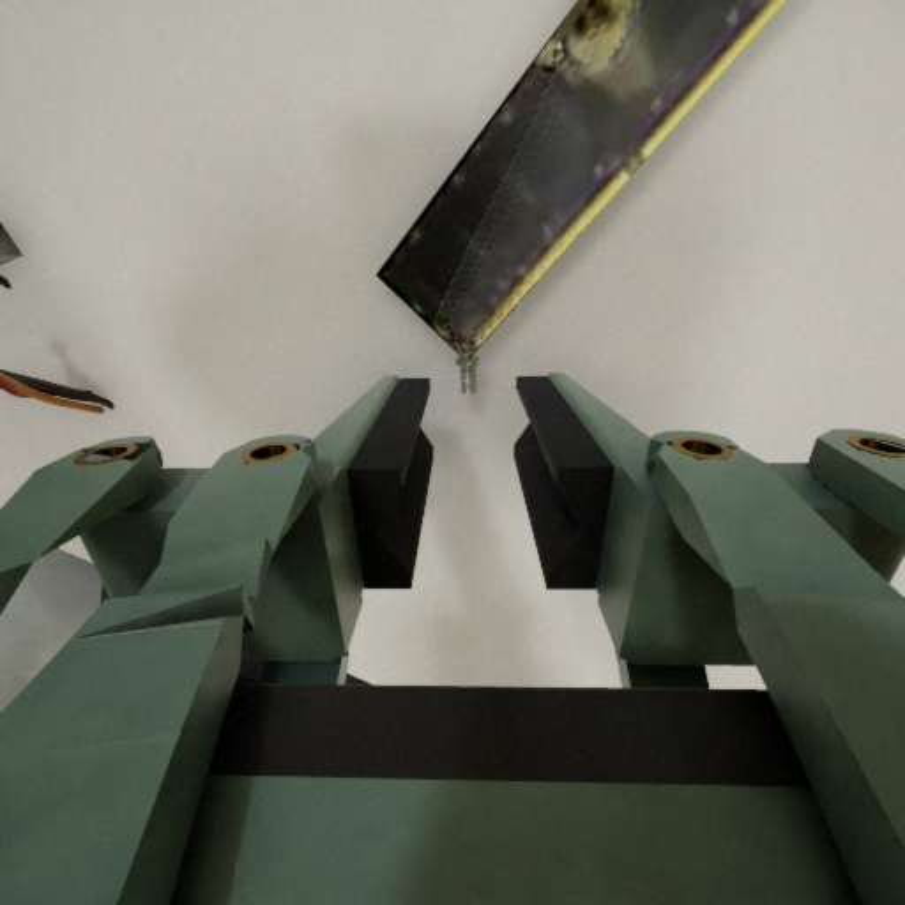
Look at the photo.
How far above or below the gripper's pointing line is the dark memory stick @ x=621, y=68 in the wrist camera image?
=> 0.071 m up.
From the tips of the fingers, how far forward along the approach axis is the point at x=594, y=29?
=> About 0.010 m.
Does the end effector need a leftward or rightward shift to align with the point at x=594, y=29?
=> Right.
For the point at x=594, y=29, give the up-or-down offset from the gripper's boresight in the wrist image.
=> 0.077 m up.
Straight-line distance, gripper fingertips to the point at x=630, y=94?
=> About 0.074 m.
